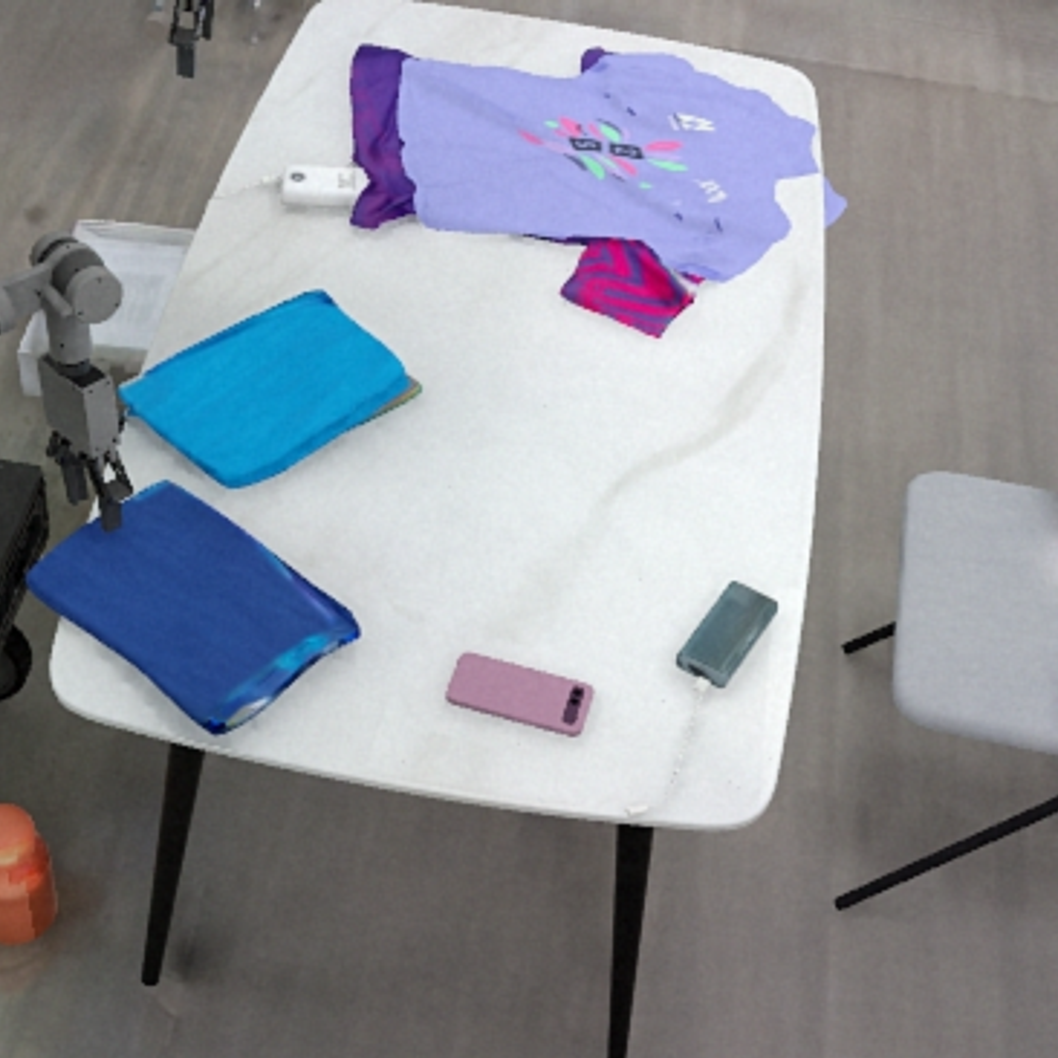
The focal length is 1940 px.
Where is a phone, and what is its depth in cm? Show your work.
Pixel: (513, 692)
Edges: (451, 675), (589, 713)
Size in the image = sqrt((589 - 451)^2 + (713 - 675)^2) = 143 px
True size: about 16.2 cm
Depth = focal length * true size / size in the image = 1940 * 16.2 / 143 = 219.8 cm
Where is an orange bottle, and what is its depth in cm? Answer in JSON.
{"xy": [1, 888], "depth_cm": 263.0}
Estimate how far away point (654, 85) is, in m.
3.02
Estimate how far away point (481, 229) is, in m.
2.77
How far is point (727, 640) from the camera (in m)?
2.24
